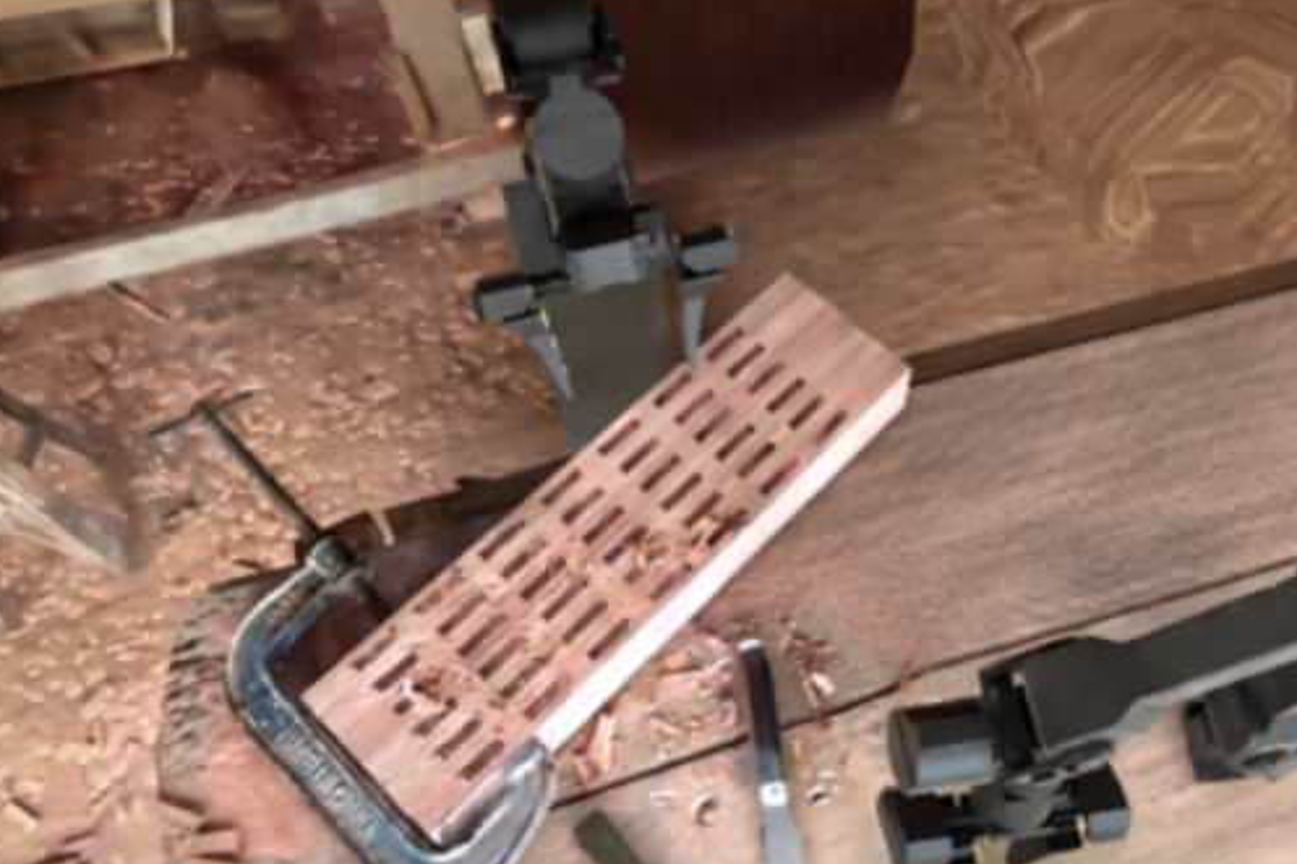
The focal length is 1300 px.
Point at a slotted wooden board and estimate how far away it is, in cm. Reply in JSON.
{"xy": [413, 685], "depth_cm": 102.5}
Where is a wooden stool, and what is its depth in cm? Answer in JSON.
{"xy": [14, 471], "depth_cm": 166.9}
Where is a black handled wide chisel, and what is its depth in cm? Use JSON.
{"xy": [760, 719], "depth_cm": 108.8}
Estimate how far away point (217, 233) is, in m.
1.971
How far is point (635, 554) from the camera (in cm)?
109.9
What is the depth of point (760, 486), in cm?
113.4
